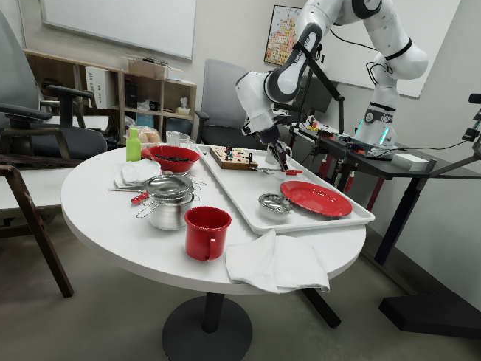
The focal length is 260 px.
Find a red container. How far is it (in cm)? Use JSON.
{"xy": [167, 165], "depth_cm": 81.2}
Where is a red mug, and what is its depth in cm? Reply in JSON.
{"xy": [201, 235], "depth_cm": 48.8}
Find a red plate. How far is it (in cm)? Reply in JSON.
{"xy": [325, 204], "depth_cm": 90.2}
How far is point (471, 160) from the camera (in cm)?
96.8
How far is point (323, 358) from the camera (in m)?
1.196
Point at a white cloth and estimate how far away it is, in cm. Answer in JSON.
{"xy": [293, 268], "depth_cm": 54.1}
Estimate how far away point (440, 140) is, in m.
1.978
